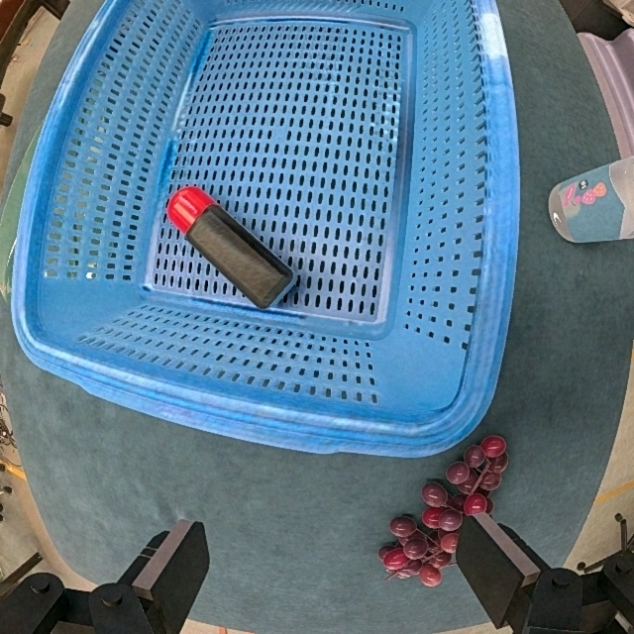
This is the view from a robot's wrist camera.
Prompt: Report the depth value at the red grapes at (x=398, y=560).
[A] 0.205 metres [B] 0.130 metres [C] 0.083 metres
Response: A

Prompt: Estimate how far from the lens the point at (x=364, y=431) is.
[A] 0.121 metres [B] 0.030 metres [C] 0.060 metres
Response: A

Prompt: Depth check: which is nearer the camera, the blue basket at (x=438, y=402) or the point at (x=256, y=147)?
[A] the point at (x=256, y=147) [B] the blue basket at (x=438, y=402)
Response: B

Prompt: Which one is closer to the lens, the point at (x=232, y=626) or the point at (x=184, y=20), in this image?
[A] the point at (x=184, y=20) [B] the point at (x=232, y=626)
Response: A

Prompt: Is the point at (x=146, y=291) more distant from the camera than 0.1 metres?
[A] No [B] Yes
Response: B

